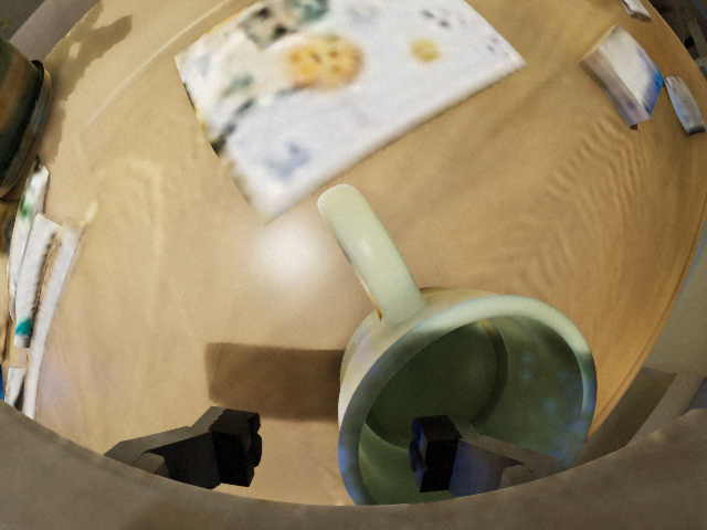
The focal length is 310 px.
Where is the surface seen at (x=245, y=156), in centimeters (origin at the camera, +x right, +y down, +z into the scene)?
(-6.2, -6.2, 16.1)

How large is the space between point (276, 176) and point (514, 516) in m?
0.170

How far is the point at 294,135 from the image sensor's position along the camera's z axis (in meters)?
0.162

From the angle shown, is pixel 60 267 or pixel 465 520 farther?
pixel 60 267

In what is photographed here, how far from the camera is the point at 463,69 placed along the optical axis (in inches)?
6.53

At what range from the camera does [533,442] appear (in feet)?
0.359

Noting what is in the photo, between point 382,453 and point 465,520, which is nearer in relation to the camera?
point 465,520

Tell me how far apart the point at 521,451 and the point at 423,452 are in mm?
25

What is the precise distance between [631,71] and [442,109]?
0.200 metres

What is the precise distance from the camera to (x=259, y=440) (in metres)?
0.079

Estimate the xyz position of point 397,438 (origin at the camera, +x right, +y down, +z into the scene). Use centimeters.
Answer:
(2.5, 9.8, 15.3)

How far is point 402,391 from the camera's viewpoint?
154 millimetres

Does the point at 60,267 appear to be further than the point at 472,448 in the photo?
Yes

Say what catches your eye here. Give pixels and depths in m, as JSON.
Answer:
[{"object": "small white ointment tube", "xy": [22, 372], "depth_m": 0.149}, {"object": "long thin white tube", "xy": [45, 317], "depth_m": 0.153}, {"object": "white leaflet", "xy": [265, 107], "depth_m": 0.161}]

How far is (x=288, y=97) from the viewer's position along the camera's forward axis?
0.531ft

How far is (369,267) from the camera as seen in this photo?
0.095 m

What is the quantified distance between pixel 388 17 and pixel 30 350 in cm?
39.2

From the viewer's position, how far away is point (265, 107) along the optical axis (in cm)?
16.1
